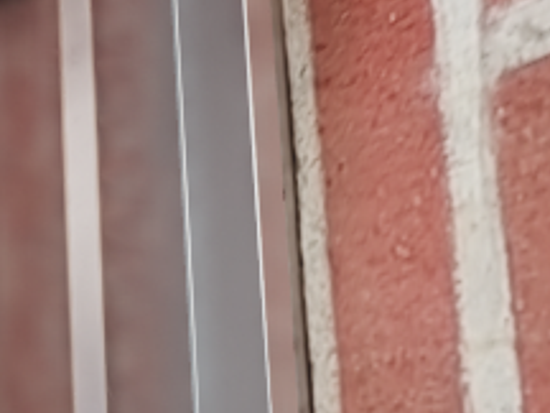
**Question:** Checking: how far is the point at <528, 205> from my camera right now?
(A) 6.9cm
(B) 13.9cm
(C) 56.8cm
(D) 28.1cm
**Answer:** (D)

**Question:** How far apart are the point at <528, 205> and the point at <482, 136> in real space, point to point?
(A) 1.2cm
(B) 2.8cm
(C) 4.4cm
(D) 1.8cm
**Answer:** (B)

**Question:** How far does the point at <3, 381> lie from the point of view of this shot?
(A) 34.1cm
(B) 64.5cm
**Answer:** (A)

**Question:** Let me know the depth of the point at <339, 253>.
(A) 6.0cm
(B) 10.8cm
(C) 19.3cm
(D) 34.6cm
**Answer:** (D)

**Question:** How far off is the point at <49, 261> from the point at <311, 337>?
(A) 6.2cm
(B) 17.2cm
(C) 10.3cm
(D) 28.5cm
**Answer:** (C)

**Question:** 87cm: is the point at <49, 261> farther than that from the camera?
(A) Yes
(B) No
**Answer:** (B)

